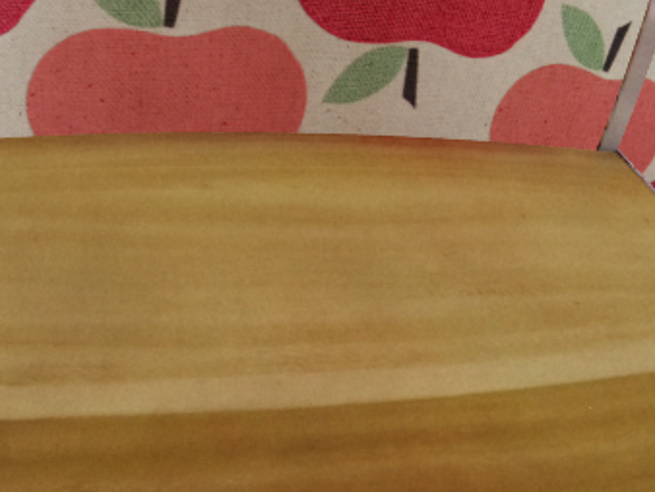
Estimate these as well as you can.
[request] Which of the spot at (47, 440) and the spot at (436, 246) is at the front, depth-wise? Reply in plain English.
[reply] Measured from the camera, the closer of the spot at (47, 440) and the spot at (436, 246) is the spot at (47, 440).
[request] the depth at the spot at (586, 390), in cm? Round it. Reply in plain English.
[reply] The z-distance from the camera to the spot at (586, 390) is 16 cm.
[request] Depth estimate for the spot at (440, 396), please. Report lengths in cm. Round it. Reply in plain English.
[reply] In camera coordinates, the spot at (440, 396) has a depth of 15 cm.
[request] is the spot at (551, 266) closer than 30 cm to the camera
[reply] yes
[request] How far from the camera would you say the spot at (225, 74) is, in cm? Round it. Reply in plain English.
[reply] By my estimate, the spot at (225, 74) is 42 cm from the camera.
[request] Estimate the camera's range to the spot at (586, 454). Report lengths in cm. Round it. Reply in plain English.
[reply] Relative to the camera, the spot at (586, 454) sits at a depth of 15 cm.
